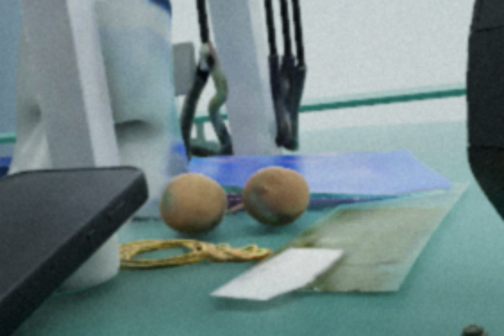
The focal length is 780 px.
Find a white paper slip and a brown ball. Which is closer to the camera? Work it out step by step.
White paper slip: pixel (295, 270), depth ≈ 33.4 cm
Brown ball: pixel (270, 186), depth ≈ 43.8 cm
Compare the depths: 33.4 < 43.8
Closer to the camera: white paper slip
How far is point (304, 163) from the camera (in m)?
0.715
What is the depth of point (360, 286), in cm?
30.5
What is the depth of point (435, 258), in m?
0.345
